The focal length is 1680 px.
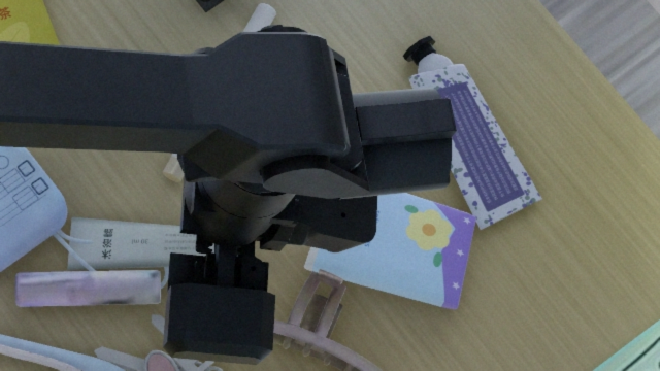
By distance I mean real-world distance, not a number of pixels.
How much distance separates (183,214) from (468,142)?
9.45 inches

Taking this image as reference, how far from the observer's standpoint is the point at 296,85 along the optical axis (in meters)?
0.817

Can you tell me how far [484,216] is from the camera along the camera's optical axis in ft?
3.672

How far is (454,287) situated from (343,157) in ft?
0.790

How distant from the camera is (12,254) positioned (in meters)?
1.076

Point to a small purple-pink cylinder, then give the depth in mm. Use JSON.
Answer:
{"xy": [68, 287], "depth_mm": 1072}

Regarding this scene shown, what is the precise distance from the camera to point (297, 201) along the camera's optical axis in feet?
3.108

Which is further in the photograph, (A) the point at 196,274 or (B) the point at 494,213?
(B) the point at 494,213

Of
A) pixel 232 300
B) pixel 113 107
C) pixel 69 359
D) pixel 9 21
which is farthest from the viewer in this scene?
pixel 9 21

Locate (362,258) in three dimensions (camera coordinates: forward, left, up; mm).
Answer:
(1079, -21, -47)

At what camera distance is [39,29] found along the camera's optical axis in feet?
3.745

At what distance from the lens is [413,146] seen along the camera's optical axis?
89.9cm

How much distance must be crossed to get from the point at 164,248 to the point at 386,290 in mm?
146

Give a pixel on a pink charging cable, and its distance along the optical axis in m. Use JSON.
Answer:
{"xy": [44, 361], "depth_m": 1.062}

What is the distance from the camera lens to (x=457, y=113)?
1.127m

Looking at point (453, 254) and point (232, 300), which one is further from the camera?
point (453, 254)

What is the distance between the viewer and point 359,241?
97.8cm

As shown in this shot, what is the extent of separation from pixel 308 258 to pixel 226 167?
0.272m

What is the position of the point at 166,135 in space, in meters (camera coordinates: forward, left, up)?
(0.790, 0.077, 0.024)

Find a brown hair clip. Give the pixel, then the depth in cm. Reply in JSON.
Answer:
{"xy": [293, 335], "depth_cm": 105.9}
